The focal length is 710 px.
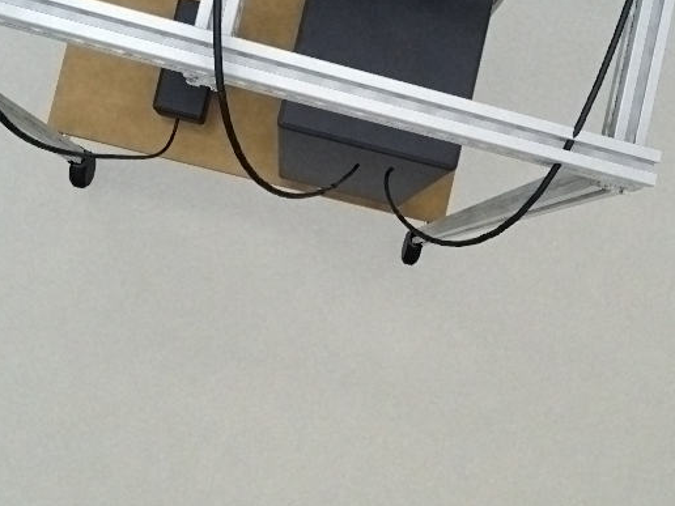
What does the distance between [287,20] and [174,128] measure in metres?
0.199

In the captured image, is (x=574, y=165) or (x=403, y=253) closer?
(x=574, y=165)

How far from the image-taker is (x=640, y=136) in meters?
0.402

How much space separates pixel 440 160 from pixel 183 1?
1.407ft

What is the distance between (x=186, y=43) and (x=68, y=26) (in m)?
0.056

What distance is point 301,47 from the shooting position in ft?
1.985

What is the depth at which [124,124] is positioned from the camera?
0.889 meters

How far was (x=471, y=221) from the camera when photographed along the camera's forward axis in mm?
688

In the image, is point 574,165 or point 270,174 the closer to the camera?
point 574,165

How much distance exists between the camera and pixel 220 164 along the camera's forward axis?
0.896m

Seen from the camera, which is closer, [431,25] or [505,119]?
[505,119]

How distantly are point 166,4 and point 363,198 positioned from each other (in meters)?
0.338

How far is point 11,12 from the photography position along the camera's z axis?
35.8cm

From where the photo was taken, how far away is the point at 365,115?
1.256 feet

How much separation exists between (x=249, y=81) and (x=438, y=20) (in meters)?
0.303

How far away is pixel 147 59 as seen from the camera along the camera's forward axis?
37.5 centimetres

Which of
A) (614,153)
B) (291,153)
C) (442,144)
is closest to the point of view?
(614,153)

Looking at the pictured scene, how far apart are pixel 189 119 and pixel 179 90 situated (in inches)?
1.36

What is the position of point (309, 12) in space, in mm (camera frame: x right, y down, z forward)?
(-23, -203, 607)

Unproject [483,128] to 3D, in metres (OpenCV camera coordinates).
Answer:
(0.077, -0.066, 0.374)

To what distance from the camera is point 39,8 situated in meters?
0.365

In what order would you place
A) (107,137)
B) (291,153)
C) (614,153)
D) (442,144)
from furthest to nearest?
1. (107,137)
2. (291,153)
3. (442,144)
4. (614,153)

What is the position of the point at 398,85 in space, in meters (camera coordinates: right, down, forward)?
(0.032, -0.087, 0.371)
